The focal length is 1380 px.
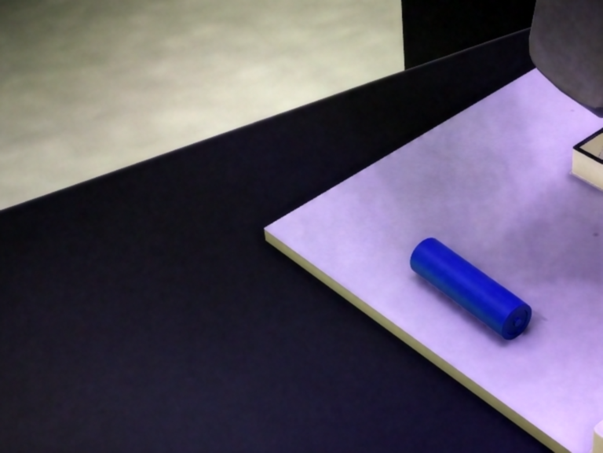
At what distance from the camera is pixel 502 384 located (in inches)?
18.52

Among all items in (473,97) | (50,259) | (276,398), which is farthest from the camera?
(473,97)

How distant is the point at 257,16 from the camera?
6.994 feet

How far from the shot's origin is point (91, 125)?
194.4 cm

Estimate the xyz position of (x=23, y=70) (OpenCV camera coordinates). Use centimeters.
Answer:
(-41.6, -23.4, 207.2)

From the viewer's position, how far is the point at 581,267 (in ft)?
1.68

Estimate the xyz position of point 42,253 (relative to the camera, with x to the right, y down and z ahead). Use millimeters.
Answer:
(-104, 11, 556)

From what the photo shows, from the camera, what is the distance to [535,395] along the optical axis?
18.32 inches

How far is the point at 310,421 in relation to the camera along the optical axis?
47.4 centimetres

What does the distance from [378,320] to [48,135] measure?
58.51 inches

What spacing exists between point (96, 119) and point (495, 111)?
4.639 feet

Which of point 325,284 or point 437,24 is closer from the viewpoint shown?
point 325,284

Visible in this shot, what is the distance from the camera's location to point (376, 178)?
0.56 metres

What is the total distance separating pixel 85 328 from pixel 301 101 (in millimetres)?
1443

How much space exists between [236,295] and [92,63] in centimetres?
159.4

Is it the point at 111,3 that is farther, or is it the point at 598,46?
the point at 111,3

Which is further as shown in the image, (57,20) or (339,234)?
(57,20)

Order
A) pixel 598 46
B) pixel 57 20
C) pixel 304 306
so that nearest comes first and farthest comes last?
pixel 598 46
pixel 304 306
pixel 57 20

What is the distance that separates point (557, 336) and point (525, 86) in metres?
0.16

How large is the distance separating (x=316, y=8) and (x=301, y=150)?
1.57m

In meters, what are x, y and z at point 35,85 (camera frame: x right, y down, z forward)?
(-0.392, -0.208, 2.037)

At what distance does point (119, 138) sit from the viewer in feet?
6.28

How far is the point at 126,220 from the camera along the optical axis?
56.8cm
